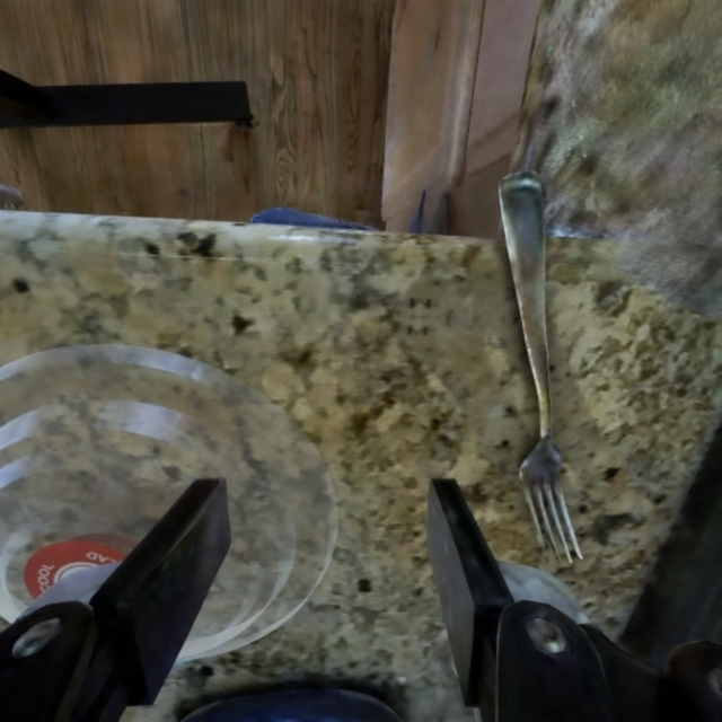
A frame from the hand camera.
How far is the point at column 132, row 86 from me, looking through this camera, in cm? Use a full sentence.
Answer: The point at column 132, row 86 is at a depth of 78.8 cm.
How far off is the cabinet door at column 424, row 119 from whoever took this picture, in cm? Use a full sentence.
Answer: From the viewpoint of this photo, the cabinet door at column 424, row 119 is 46.7 cm away.
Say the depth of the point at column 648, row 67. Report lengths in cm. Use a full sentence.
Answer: Along the camera's viewing axis, the point at column 648, row 67 is 13.2 cm out.
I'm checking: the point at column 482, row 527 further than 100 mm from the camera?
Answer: Yes.
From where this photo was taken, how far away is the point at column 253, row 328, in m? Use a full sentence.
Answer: Looking through the camera, the point at column 253, row 328 is about 0.158 m away.
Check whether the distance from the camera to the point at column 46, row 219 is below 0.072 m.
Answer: No.
